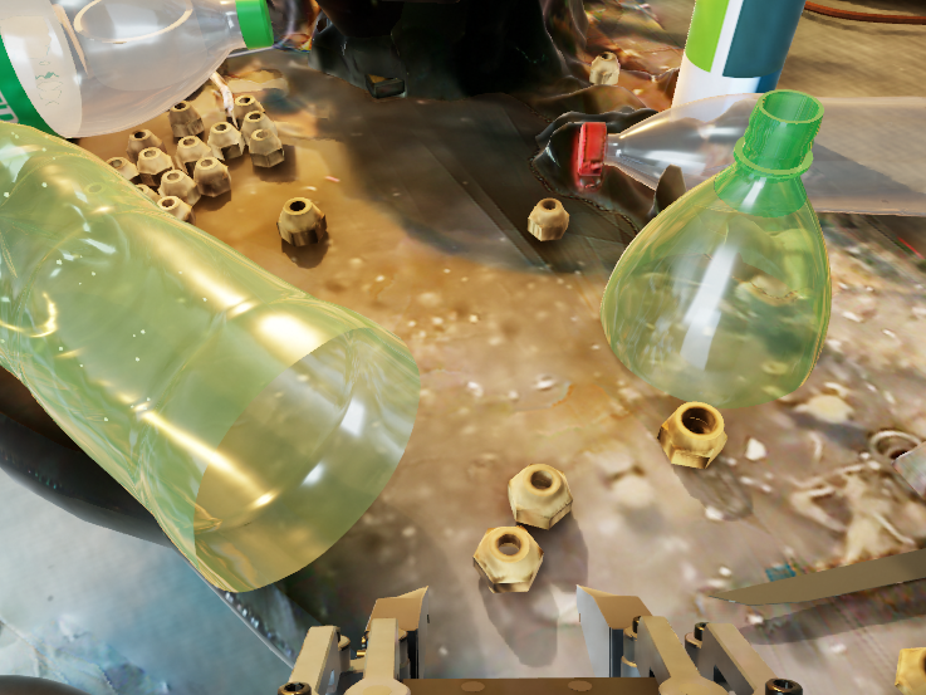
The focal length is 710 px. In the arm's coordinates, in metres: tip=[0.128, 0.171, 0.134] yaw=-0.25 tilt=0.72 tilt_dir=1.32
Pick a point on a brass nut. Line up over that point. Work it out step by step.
Brass nut: at (529, 559)
Going straight down, the gripper lands at: (496, 648)
Offset right in the image ≈ 0.013 m
Offset up in the image ≈ 0.028 m
Image right, in the arm's axes = (cos(yaw), sin(yaw)) = (cos(-0.25), sin(-0.25)) = (0.969, -0.247)
Image up, in the arm's axes = (-sin(yaw), cos(yaw)) = (0.247, 0.969)
Move = offset right × image right + offset up × image up = 0.013 × (0.969, -0.247) + 0.028 × (0.247, 0.969) = (0.020, 0.024) m
Goal = tip + move = (0.128, 0.171) + (0.020, 0.024) = (0.148, 0.195) m
Length of the move = √(0.020² + 0.024²) = 0.031 m
Already lined up (within 0.02 m)? 0.031 ≥ 0.02, so no
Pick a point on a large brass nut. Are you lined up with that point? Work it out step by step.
Large brass nut: at (915, 681)
Going straight down, the gripper lands at: (496, 648)
Offset right in the image ≈ 0.150 m
Offset up in the image ≈ -0.016 m
Image right, in the arm's axes = (cos(yaw), sin(yaw)) = (cos(-0.25), sin(-0.25)) = (0.969, -0.247)
Image up, in the arm's axes = (-sin(yaw), cos(yaw)) = (0.247, 0.969)
Move = offset right × image right + offset up × image up = 0.150 × (0.969, -0.247) + (-0.016) × (0.247, 0.969) = (0.141, -0.053) m
Goal = tip + move = (0.128, 0.171) + (0.141, -0.053) = (0.269, 0.118) m
Length of the move = √(0.141² + (-0.053)²) = 0.151 m
Lined up (within 0.02 m)? 0.151 ≥ 0.02, so no
